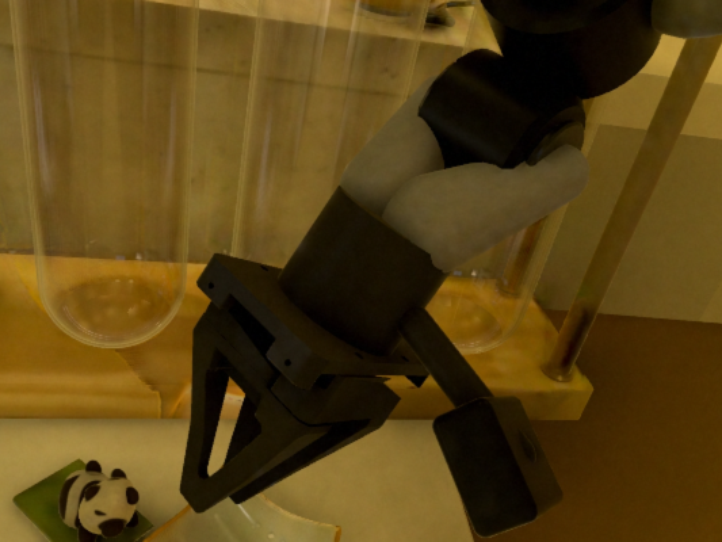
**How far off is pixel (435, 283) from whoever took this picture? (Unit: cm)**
26.5 cm.

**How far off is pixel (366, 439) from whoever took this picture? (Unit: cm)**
48.7 cm.

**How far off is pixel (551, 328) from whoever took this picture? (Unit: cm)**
58.9 cm.

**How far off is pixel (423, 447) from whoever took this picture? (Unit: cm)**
49.1 cm.

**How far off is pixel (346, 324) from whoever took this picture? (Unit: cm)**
25.5 cm.

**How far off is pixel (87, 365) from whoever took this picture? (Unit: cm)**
45.3 cm.

